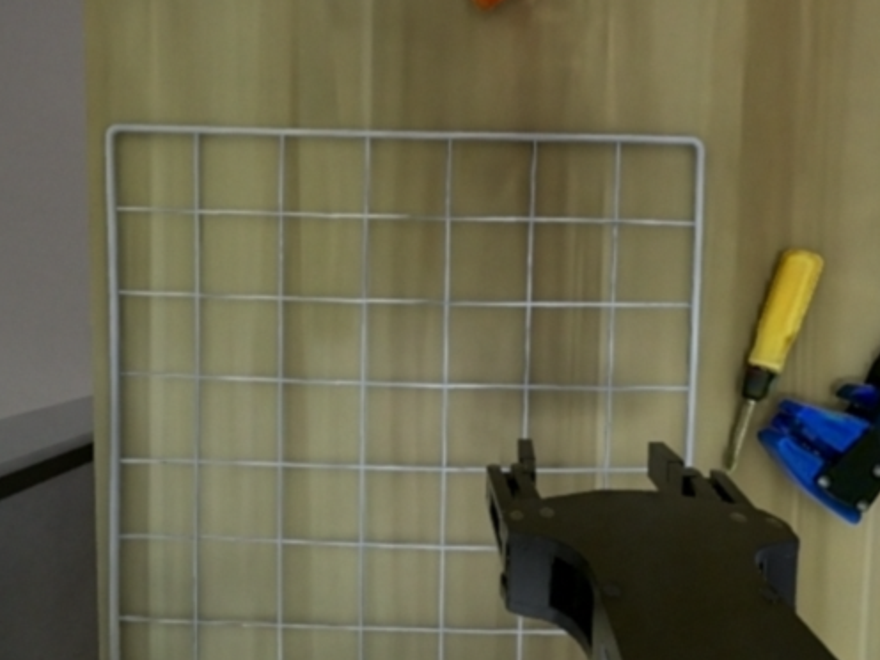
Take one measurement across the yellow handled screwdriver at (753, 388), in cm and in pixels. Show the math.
Real size: about 13.1 cm
Opposite edges: (725, 466), (805, 252)
Size in the image = sqrt((805 - 725)^2 + (466 - 252)^2) = 228 px
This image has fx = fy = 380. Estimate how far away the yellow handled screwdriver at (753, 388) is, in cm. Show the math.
Depth = focal length * real size / size in the image = 380 * 13.1 / 228 = 21.8 cm
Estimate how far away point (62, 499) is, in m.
0.28
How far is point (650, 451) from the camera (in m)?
0.18
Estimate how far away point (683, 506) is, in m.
0.12
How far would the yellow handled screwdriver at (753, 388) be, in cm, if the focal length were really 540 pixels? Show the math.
Depth = focal length * real size / size in the image = 540 * 13.1 / 228 = 31.0 cm
